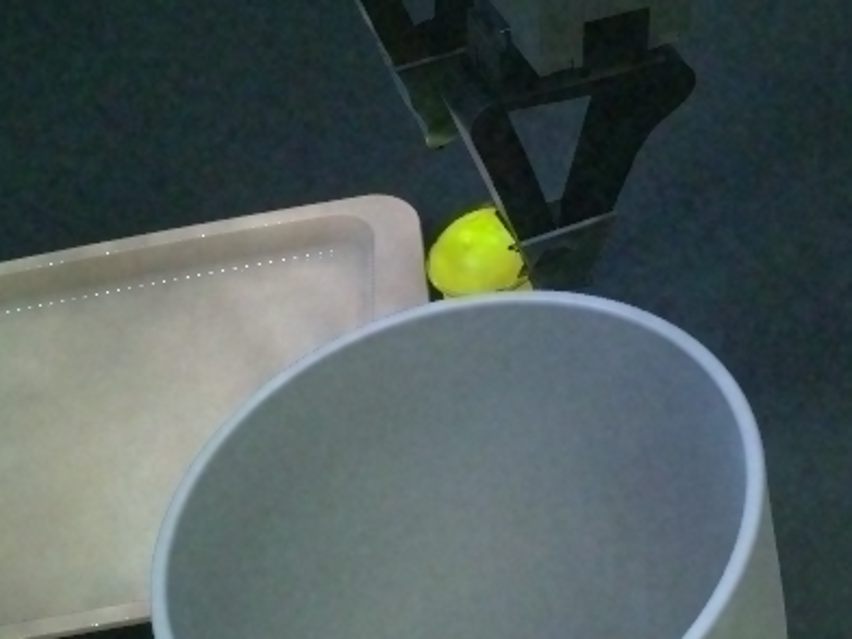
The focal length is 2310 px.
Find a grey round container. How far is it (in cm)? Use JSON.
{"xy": [533, 468], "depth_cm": 52.0}
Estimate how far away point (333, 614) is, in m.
0.519
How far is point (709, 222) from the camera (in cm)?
65.4
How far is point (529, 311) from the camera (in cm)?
48.7
